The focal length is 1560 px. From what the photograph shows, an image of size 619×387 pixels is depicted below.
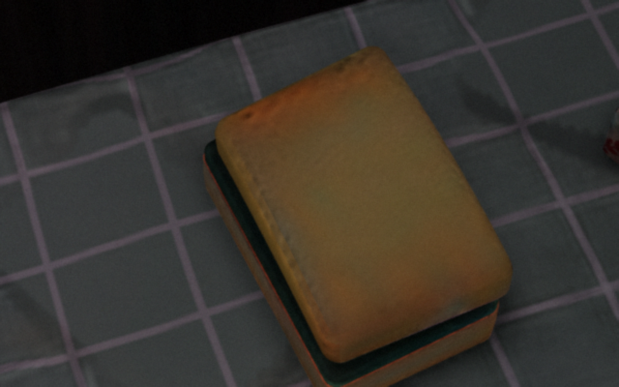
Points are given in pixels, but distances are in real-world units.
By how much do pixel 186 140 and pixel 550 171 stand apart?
139 mm

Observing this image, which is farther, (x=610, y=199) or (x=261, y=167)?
(x=610, y=199)

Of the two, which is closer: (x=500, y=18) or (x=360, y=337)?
(x=360, y=337)

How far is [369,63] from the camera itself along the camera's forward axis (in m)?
0.55

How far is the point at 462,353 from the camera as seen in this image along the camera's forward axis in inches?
21.77

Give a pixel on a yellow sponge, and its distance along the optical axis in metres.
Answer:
(396,234), 0.511 metres

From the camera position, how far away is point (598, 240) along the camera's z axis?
575mm

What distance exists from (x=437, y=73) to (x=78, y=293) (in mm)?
165

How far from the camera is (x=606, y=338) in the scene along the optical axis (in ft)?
1.82

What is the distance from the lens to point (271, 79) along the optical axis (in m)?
0.61

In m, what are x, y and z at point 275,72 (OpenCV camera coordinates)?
(-0.013, -0.047, 0.609)

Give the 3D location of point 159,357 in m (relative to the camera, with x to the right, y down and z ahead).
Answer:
(-0.053, 0.057, 0.546)

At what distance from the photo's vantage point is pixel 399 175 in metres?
0.52

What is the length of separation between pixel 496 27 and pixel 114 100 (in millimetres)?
154

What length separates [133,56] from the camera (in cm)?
84.8

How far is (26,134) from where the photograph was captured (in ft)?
1.94

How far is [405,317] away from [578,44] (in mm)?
168

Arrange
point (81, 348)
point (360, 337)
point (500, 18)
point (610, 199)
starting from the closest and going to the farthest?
point (360, 337) < point (81, 348) < point (610, 199) < point (500, 18)
